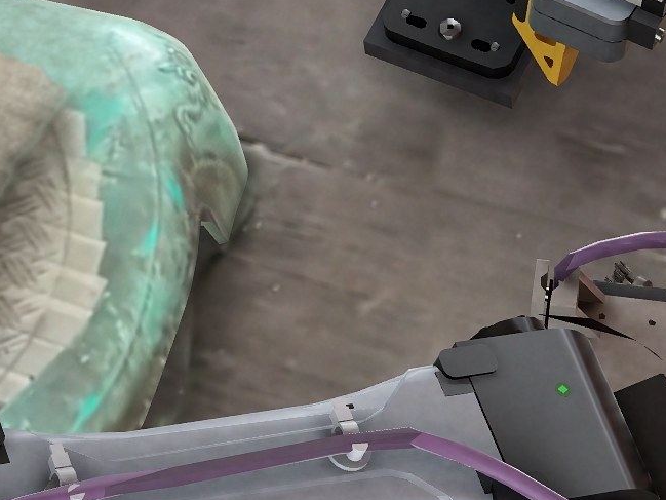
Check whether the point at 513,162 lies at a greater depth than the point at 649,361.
yes
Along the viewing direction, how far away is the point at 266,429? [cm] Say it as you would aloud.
one hundred ten centimetres
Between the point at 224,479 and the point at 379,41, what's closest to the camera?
the point at 224,479
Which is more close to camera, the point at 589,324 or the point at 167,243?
the point at 589,324
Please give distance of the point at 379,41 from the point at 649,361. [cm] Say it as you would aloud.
thirty-eight centimetres
